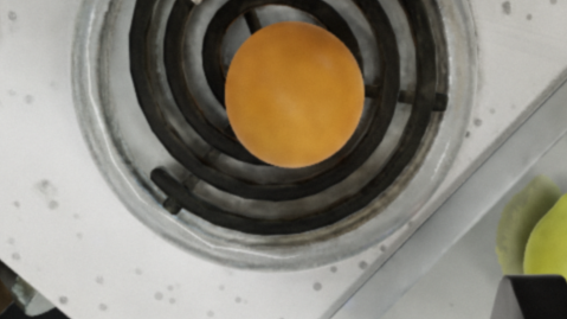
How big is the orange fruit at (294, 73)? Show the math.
True size ~ 4.1 cm
Endpoints: (294, 21), (294, 166)
Apparent size = 166 - 21 = 145 px
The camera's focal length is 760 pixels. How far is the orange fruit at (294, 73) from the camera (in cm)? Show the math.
Distance = focal length * true size / apparent size = 760 * 4.1 / 145 = 21.5 cm
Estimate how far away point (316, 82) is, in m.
0.205
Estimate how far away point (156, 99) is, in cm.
24.4
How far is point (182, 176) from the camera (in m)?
0.258
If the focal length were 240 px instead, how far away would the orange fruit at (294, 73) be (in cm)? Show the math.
Distance = focal length * true size / apparent size = 240 * 4.1 / 145 = 6.8 cm
